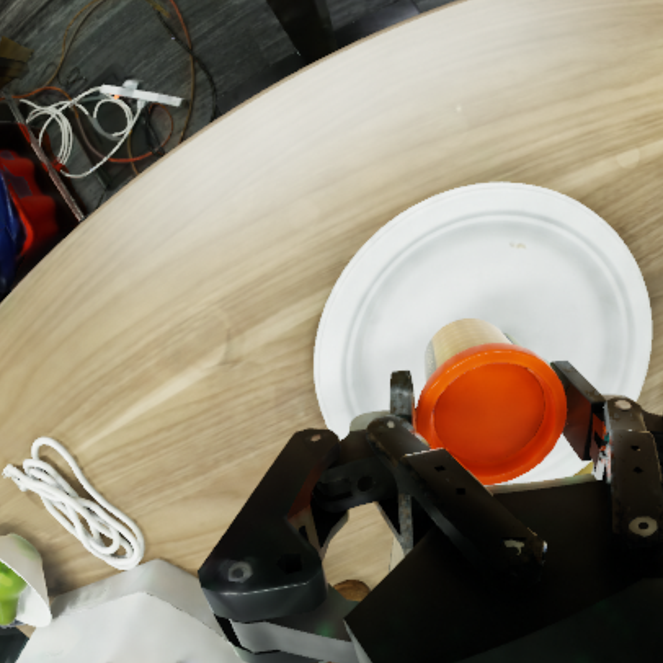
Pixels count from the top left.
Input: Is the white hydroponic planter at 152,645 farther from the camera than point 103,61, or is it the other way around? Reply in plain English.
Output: Out of the white hydroponic planter at 152,645 and point 103,61, the one further from the camera is point 103,61.
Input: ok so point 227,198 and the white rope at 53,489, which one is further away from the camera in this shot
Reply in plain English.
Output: Between the white rope at 53,489 and point 227,198, the one that lies farther from the camera is the white rope at 53,489.
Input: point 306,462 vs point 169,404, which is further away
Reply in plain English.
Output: Of point 306,462 and point 169,404, the one with the larger depth is point 169,404.
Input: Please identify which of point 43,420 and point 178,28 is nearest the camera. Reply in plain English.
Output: Point 43,420 and point 178,28 differ in depth, and the closer of them is point 43,420.
